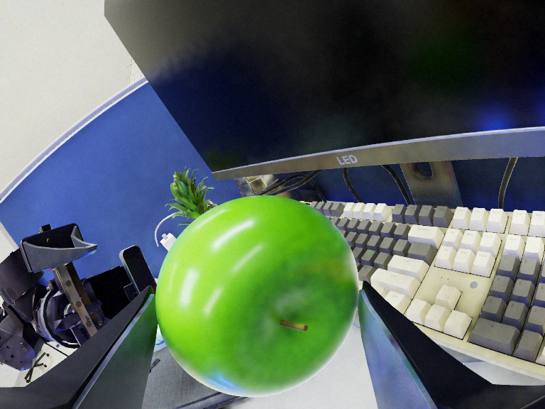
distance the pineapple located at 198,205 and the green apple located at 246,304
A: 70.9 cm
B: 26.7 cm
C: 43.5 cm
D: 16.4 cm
C
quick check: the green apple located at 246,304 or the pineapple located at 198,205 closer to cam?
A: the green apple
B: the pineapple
A
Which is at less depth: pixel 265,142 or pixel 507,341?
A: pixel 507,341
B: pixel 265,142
A
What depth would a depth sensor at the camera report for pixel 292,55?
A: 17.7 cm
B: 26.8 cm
A
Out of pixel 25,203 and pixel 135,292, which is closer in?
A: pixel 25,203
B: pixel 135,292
B
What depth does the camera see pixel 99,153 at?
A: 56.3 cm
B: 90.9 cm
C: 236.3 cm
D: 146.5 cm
A
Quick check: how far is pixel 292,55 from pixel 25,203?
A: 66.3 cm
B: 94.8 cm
A
